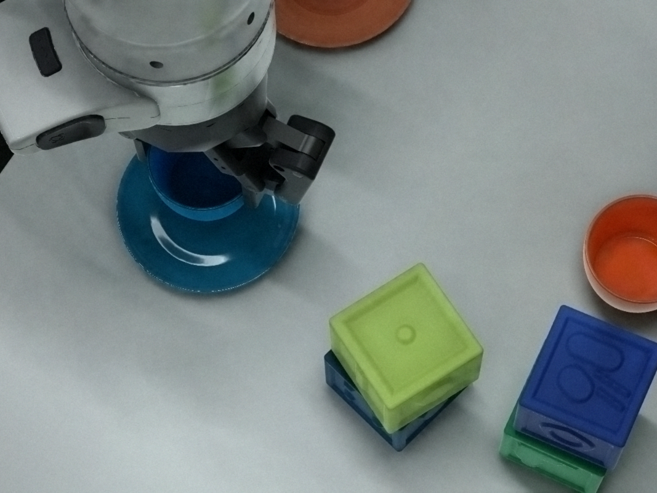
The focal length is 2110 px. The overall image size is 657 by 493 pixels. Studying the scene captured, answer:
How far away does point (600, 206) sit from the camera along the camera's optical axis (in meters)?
1.129

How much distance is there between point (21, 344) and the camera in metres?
1.113

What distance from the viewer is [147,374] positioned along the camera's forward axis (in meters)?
1.107

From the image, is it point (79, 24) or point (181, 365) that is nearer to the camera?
point (79, 24)

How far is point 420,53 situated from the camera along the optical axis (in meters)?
1.159

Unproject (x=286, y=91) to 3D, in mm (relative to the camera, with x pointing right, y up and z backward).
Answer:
(-23, 85, -1154)

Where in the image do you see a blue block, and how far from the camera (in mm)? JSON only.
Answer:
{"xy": [560, 399], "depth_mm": 989}

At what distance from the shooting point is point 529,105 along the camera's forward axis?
1.148 metres

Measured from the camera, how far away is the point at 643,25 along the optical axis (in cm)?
116.0

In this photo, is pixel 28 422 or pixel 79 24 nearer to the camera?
pixel 79 24

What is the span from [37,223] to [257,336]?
0.444ft

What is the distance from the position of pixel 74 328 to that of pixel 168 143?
0.635ft

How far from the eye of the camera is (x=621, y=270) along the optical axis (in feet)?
3.655

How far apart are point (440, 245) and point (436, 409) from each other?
96mm

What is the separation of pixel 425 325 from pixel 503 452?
109mm

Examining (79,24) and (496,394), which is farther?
(496,394)

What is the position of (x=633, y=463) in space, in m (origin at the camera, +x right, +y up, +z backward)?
(0.157, -0.112, -1.086)

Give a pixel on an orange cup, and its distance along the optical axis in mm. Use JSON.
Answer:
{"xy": [626, 262], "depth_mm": 1115}

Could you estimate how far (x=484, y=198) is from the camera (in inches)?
44.57

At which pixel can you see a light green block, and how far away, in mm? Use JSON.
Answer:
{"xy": [395, 347], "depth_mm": 1001}
